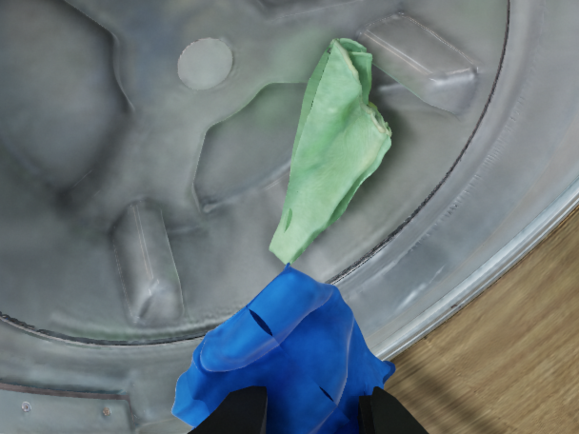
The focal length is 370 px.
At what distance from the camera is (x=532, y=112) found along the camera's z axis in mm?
143

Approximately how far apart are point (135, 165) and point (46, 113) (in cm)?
5.4

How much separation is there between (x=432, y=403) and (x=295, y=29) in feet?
0.884

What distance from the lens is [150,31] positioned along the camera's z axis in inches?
5.17

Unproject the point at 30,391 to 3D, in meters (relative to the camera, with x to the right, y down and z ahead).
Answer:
(-0.108, 0.073, 0.117)

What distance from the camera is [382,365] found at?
133 mm

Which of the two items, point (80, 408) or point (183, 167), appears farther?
point (183, 167)

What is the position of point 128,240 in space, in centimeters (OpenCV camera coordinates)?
(-8.7, 1.3, 18.9)

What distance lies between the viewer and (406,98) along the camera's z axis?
0.198m

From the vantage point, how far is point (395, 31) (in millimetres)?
169

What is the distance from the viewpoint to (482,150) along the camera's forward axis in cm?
16.9

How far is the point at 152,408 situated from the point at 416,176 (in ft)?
0.613

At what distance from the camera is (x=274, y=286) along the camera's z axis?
0.093 meters

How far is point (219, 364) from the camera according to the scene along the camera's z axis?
0.330 feet

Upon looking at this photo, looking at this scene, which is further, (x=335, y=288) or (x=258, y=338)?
(x=335, y=288)

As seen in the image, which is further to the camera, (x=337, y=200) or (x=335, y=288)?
(x=337, y=200)

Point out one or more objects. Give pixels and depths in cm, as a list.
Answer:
- green cloth [352,153]: 17.7 cm

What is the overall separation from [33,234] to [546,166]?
252 millimetres
